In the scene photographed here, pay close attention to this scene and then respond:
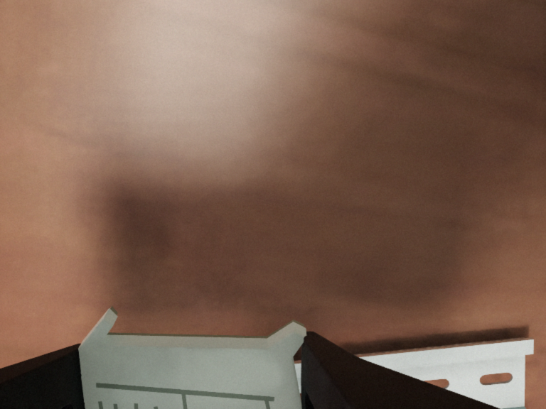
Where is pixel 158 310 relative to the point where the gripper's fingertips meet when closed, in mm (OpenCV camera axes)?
(-19, -3, 52)

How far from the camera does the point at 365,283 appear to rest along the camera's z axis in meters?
0.18

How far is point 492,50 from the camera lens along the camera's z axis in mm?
160

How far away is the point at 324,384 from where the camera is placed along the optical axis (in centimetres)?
9.0

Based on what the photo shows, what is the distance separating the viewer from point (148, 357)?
125mm

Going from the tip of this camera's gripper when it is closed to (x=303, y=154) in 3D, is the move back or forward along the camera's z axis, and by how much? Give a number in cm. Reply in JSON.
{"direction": "forward", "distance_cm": 3.5}

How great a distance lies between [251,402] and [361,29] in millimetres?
97

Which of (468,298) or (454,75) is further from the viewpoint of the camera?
(468,298)

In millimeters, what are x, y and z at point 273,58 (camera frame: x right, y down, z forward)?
(0, -39, 162)

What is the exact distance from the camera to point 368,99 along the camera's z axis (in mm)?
165

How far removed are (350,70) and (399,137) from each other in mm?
23

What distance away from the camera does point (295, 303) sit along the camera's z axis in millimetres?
186

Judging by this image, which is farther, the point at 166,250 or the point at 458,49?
the point at 166,250

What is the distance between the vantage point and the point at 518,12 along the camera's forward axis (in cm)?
15.7

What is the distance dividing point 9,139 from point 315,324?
0.10 meters

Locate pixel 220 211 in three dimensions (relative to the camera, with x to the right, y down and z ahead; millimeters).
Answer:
(-15, 2, 176)

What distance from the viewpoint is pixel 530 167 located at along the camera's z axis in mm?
171

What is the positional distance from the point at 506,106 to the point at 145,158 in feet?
0.33

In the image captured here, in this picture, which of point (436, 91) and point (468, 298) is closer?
point (436, 91)

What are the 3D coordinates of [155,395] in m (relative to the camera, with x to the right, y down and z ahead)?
(-0.025, 0.040, 0.128)

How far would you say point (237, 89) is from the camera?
0.16 m

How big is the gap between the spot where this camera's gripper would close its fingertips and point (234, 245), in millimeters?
51

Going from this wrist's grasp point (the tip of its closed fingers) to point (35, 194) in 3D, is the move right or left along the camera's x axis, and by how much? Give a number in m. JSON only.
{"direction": "left", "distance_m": 0.051}
